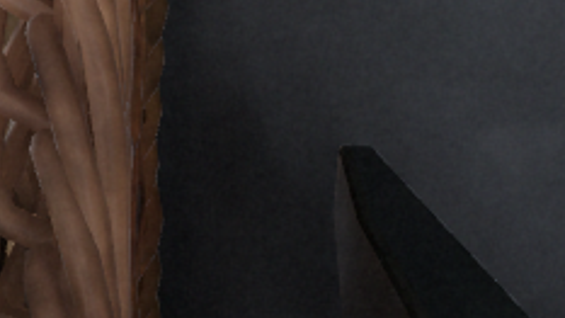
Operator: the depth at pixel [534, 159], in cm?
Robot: approximately 11.9 centimetres
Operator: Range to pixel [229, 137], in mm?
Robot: approximately 139 millimetres
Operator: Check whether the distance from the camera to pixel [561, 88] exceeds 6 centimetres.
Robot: yes
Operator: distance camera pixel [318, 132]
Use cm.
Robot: approximately 13.2 centimetres
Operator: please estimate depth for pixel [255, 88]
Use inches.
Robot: approximately 5.4 inches
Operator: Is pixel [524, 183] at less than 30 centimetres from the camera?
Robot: yes
